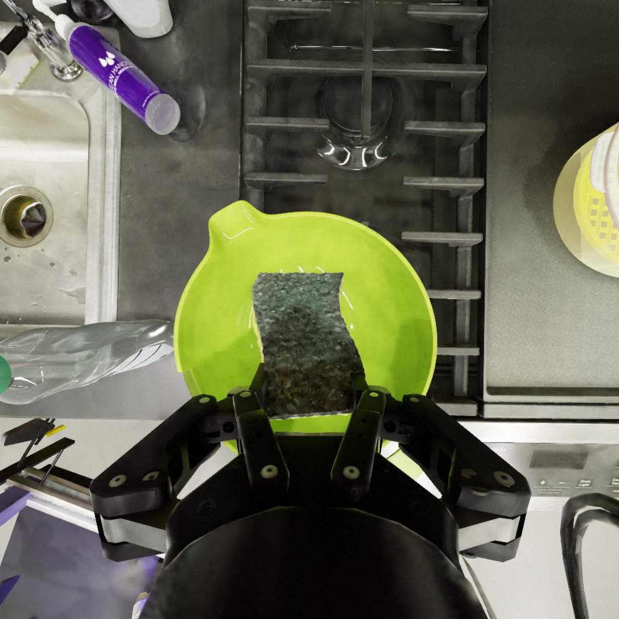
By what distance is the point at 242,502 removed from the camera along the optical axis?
0.083m

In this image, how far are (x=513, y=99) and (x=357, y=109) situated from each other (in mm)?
163

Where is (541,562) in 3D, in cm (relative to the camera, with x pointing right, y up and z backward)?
(104.8, -114.1, -126.2)

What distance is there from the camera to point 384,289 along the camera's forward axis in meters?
0.248

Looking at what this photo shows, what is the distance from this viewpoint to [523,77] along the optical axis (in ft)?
0.972

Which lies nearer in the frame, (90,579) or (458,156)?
(458,156)

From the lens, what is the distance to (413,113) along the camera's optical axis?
360mm

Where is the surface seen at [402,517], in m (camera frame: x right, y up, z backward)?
(0.026, -0.059, -0.079)

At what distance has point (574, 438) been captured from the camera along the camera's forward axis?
31.8 centimetres

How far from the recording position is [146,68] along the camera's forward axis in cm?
38.8

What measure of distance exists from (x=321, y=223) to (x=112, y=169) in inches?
13.98

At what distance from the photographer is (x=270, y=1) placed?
0.283m

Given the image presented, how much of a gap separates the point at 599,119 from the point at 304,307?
38.4 cm

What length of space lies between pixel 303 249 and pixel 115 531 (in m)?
0.214

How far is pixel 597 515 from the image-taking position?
0.120 meters

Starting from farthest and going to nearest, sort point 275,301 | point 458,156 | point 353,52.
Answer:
point 353,52
point 458,156
point 275,301

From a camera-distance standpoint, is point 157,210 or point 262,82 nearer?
point 262,82

